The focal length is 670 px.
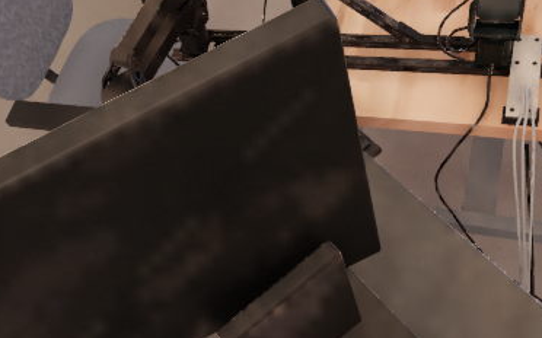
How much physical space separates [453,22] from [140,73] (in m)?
0.633

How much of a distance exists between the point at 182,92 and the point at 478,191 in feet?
4.554

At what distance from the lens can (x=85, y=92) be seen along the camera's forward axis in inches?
79.69

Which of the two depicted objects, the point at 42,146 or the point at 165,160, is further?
the point at 165,160

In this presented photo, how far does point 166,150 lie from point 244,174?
9.8cm

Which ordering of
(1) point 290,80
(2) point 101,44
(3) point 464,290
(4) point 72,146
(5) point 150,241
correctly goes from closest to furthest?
(4) point 72,146
(1) point 290,80
(5) point 150,241
(3) point 464,290
(2) point 101,44

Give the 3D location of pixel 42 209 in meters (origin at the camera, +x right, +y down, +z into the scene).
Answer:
(-0.194, 0.034, 0.556)

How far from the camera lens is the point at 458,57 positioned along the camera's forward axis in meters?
1.286

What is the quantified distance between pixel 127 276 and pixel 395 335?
1.425 feet

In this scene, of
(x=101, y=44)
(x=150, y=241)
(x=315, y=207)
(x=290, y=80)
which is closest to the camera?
(x=290, y=80)

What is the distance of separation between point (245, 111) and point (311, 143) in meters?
0.100

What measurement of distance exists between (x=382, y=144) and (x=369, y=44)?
0.909 m

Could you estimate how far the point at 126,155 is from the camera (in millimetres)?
548

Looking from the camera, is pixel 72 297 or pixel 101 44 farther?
pixel 101 44

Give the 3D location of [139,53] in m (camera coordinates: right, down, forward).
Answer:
(-0.249, -0.219, 1.250)

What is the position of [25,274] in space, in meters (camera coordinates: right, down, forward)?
(-0.232, 0.100, 0.616)

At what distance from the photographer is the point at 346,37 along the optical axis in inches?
54.92

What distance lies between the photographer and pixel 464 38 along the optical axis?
4.324 feet

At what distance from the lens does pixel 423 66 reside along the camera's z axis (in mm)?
1309

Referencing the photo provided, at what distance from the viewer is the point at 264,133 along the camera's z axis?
0.603 m

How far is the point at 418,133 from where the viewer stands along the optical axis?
225.1 centimetres

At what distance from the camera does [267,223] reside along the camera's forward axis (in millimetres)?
726

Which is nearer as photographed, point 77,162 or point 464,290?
point 77,162
